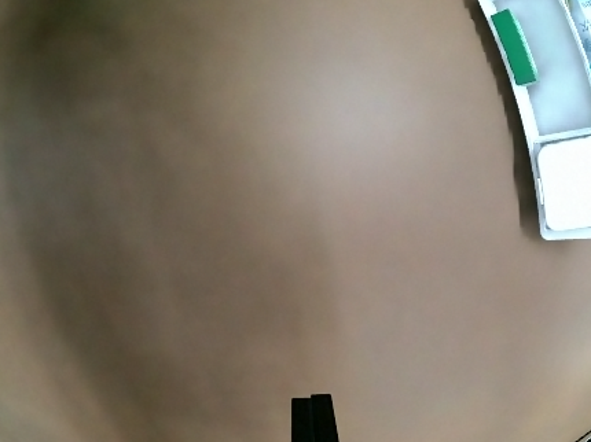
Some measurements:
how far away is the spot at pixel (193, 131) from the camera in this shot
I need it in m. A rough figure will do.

0.22 m

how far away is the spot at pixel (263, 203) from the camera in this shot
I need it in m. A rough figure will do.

0.23 m

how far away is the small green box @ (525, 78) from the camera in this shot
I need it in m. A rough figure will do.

0.18 m

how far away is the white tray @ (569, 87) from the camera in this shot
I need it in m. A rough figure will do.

0.17 m

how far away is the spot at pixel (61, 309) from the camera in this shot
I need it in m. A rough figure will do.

0.24 m

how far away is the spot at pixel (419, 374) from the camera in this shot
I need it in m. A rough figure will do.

0.25 m

